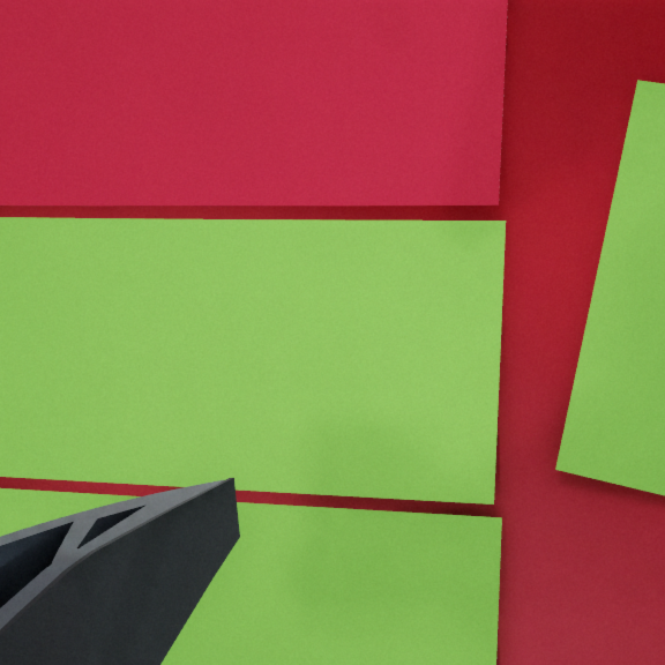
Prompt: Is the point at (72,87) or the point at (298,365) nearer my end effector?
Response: The point at (298,365)

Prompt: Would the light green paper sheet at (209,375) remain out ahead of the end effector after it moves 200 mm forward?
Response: No

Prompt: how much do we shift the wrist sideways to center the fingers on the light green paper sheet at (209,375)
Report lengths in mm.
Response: 69 mm to the left

